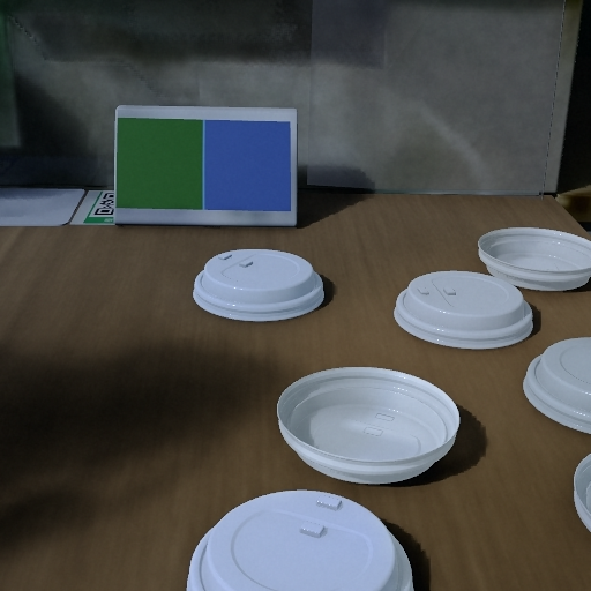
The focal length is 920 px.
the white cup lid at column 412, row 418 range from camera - 17 inches
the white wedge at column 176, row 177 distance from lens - 27 inches
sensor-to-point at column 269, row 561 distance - 13 inches
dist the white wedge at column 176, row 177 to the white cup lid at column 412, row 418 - 13 inches
